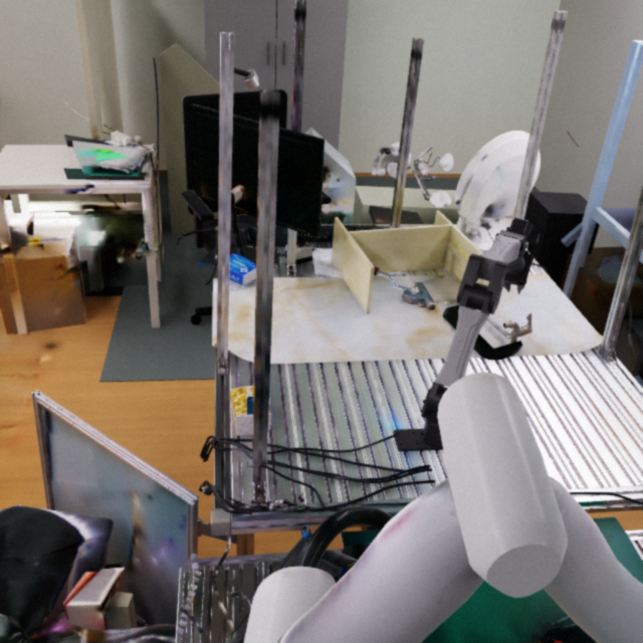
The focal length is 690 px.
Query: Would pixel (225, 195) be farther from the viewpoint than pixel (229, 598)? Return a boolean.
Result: True
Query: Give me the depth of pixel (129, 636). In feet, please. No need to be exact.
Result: 5
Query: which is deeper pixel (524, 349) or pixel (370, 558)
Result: pixel (524, 349)
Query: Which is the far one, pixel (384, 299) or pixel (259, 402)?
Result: pixel (384, 299)
